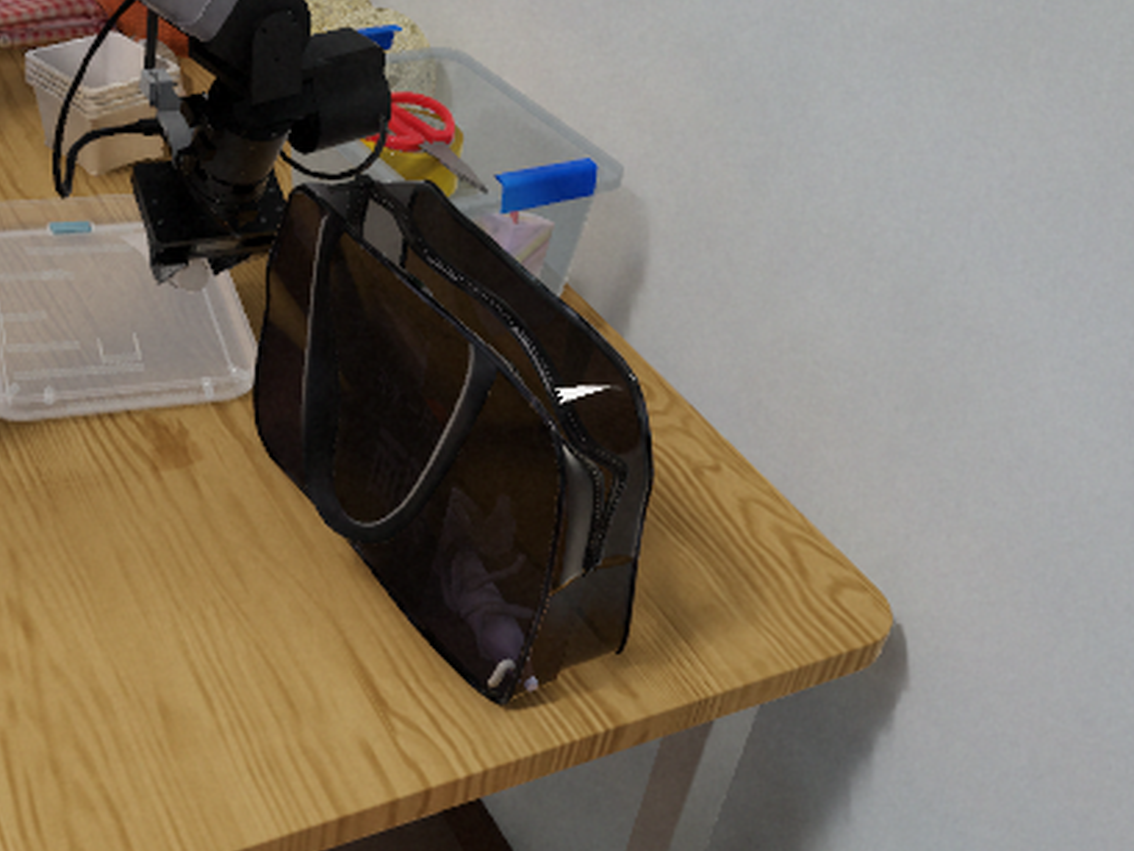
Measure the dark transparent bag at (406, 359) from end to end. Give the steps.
Physical span ≈ 32.3 cm
Edge pixels: (282, 214), (632, 625)
Span in pixels = √((632 - 282)² + (625 - 214)²) = 540 px
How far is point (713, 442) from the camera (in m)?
1.031
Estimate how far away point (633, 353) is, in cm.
111.5
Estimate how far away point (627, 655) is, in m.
0.847
